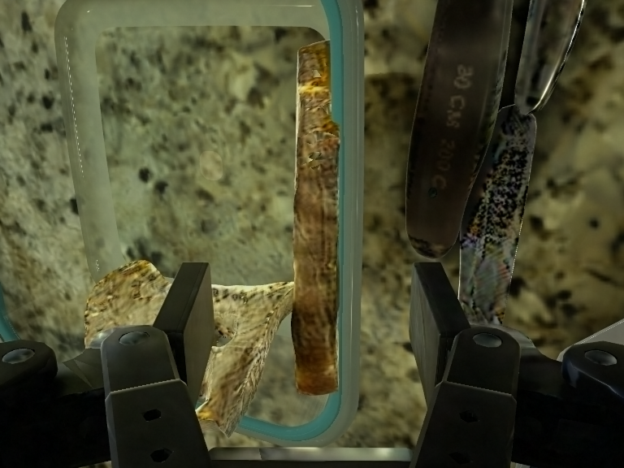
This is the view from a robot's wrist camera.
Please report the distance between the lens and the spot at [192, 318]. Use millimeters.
133 mm.
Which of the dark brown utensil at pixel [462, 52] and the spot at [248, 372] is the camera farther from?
The spot at [248, 372].
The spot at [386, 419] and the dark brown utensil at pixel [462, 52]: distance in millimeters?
157 mm.
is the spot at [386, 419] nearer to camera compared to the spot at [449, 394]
Nope.
